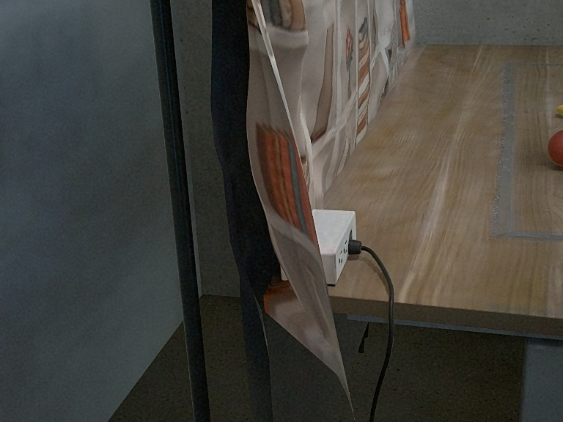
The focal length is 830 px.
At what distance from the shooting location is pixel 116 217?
2203 millimetres

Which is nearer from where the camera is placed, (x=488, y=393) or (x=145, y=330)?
(x=488, y=393)

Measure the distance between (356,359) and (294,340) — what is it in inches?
48.31

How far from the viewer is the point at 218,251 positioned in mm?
2780

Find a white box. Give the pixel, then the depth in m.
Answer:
(333, 224), 1.105 m

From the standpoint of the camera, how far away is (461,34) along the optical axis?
2.303 metres

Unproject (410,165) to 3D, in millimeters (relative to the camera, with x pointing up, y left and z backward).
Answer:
(78, -223, -1433)

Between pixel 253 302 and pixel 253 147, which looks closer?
pixel 253 147

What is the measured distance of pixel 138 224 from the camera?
7.663 feet

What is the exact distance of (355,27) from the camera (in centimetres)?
141.3

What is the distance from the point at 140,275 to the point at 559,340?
1.560m

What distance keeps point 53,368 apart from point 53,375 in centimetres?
1.8

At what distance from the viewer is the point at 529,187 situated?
1.319m

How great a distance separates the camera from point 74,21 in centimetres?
193.4

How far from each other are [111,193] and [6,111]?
50.9cm

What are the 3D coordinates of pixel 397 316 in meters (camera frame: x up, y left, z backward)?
(-0.128, -0.141, -1.008)

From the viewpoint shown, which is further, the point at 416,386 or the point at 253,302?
the point at 416,386

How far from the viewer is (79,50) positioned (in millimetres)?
1965
